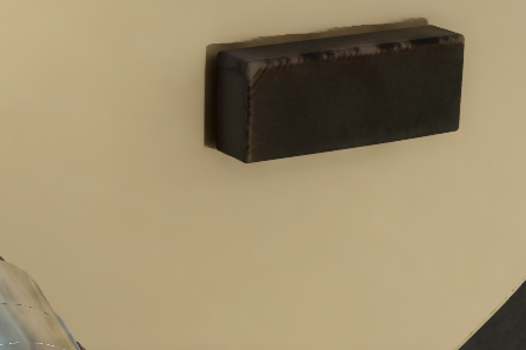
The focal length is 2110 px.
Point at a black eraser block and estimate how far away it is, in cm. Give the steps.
Pixel: (254, 83)
Opposite edges: (333, 36), (347, 149)
Size in the image = sqrt((347 - 333)^2 + (149 - 36)^2) = 114 px
Physical size ≈ 5.4 cm
Depth = focal length * physical size / size in the image = 2110 * 5.4 / 114 = 99.9 cm
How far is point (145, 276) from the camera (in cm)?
99.0
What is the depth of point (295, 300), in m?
1.04
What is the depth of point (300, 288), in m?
1.04
